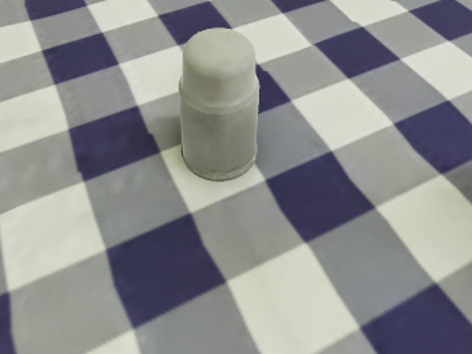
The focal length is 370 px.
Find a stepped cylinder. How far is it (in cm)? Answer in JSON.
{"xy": [221, 96], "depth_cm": 15.2}
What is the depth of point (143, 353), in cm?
14.9
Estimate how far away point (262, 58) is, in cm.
25.4
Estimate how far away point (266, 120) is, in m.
0.220
